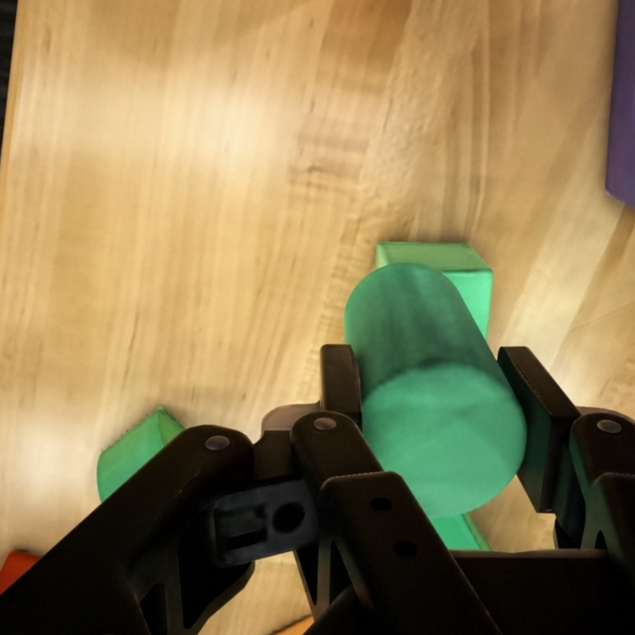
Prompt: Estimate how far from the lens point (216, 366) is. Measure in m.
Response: approx. 0.286 metres

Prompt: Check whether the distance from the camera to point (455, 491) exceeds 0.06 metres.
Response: yes

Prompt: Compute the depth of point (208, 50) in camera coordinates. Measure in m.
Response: approx. 0.240 metres

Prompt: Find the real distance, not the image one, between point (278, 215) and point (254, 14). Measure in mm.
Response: approx. 71 millimetres

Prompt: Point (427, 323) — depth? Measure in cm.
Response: approx. 15.6 centimetres

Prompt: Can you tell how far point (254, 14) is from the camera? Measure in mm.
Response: approx. 236 millimetres

